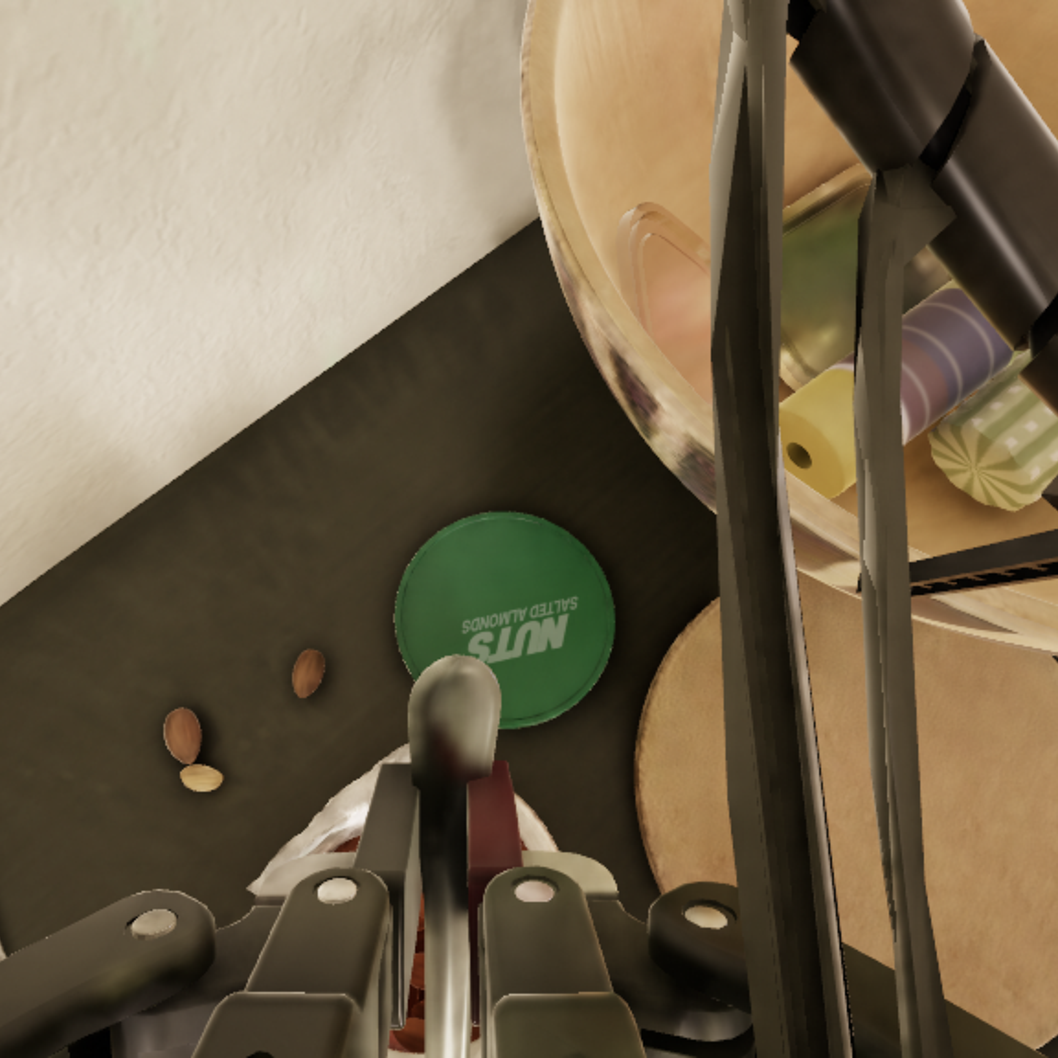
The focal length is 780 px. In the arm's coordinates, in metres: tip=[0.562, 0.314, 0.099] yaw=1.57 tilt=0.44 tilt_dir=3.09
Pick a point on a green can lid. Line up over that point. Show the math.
Green can lid: at (553, 610)
Going straight down, the gripper lands at: (449, 808)
Gap right in the picture ~ 0.041 m
Gap up in the picture ~ 0.075 m
Picture right, in the arm's axes = (cos(yaw), sin(yaw)) = (cos(1.57), sin(1.57)) = (0.001, 1.000)
Picture up, in the arm's axes = (-sin(yaw), cos(yaw)) = (-1.000, 0.001)
Move = gap right * picture right + gap up * picture up = 0.041 * (0.001, 1.000) + 0.075 * (-1.000, 0.001) = (-0.075, 0.041) m
New position = tip + move = (0.562, 0.314) + (-0.075, 0.041) = (0.487, 0.355) m
Distance to move = sqrt((-0.075)**2 + 0.041**2) = 0.085 m
Lined up before moving (within 0.02 m)? 0.085 >= 0.02, so no
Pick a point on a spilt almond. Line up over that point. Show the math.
Spilt almond: at (184, 733)
Going straight down, the gripper lands at: (449, 808)
Gap right in the picture ~ -0.100 m
Gap up in the picture ~ 0.027 m
Picture right, in the arm's axes = (cos(yaw), sin(yaw)) = (cos(1.57), sin(1.57)) = (0.001, 1.000)
Picture up, in the arm's axes = (-sin(yaw), cos(yaw)) = (-1.000, 0.001)
Move = gap right * picture right + gap up * picture up = -0.100 * (0.001, 1.000) + 0.027 * (-1.000, 0.001) = (-0.027, -0.100) m
New position = tip + move = (0.562, 0.314) + (-0.027, -0.100) = (0.535, 0.214) m
Distance to move = sqrt((-0.027)**2 + (-0.100)**2) = 0.104 m
Lined up before moving (within 0.02 m)? 0.104 >= 0.02, so no
